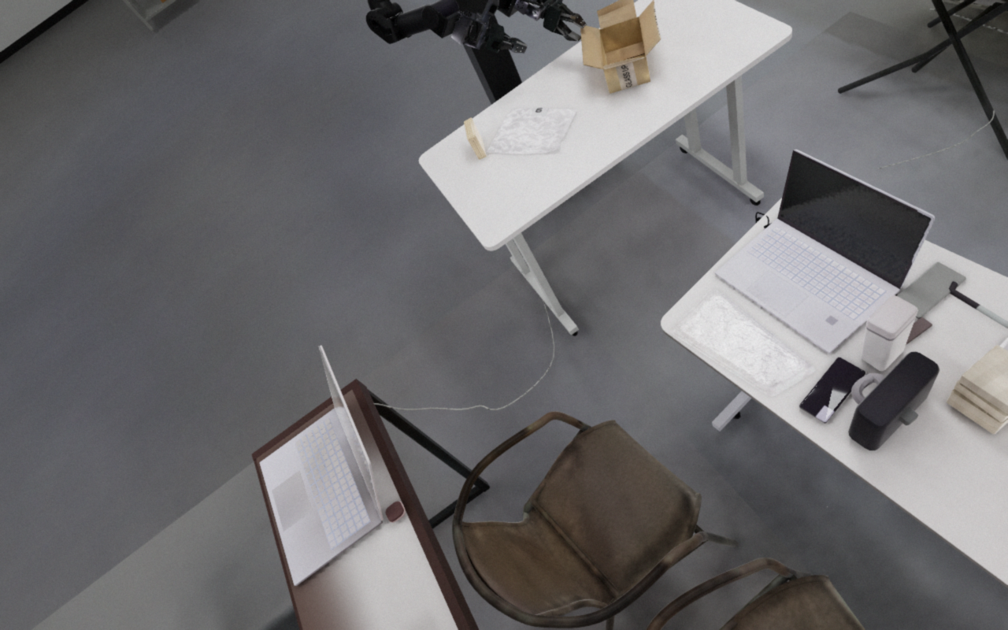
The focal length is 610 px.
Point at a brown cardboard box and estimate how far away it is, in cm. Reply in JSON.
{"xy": [609, 51], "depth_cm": 215.8}
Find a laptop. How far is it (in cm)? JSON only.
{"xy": [826, 236], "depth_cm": 157.1}
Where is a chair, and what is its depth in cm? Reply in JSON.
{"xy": [605, 561], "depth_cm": 166.6}
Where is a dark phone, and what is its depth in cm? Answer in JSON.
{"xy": [829, 401], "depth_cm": 138.8}
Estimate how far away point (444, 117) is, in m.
3.690
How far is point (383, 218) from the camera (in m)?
3.403
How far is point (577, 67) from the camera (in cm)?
218.7
